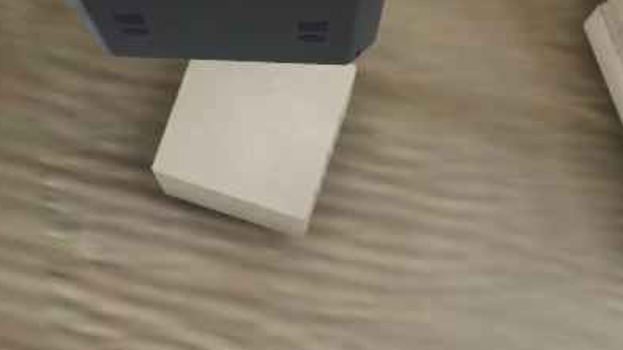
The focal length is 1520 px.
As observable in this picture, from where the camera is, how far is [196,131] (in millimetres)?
271

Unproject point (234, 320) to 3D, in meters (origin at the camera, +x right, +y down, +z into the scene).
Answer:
(-0.015, 0.028, 0.296)

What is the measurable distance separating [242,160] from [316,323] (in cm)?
4.3

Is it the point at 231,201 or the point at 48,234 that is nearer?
the point at 231,201

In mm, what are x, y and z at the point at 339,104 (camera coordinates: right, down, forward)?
(5, -13, 272)

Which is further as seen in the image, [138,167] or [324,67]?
[138,167]

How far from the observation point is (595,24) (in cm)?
29.8

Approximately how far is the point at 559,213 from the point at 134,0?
0.605 ft

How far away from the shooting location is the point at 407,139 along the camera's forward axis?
0.302 meters

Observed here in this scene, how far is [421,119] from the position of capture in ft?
0.994

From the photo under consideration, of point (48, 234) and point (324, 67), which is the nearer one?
point (324, 67)

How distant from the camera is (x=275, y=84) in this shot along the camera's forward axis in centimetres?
27.3

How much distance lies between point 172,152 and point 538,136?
7.7 centimetres

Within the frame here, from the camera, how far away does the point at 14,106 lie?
11.88 inches

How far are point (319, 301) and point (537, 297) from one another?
0.139ft

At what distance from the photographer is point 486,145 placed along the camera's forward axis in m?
0.303

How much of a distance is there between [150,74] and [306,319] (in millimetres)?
58

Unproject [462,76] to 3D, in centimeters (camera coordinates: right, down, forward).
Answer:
(3.0, -2.0, 30.5)

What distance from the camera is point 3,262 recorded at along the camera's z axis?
0.297 meters

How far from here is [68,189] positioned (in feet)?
0.983
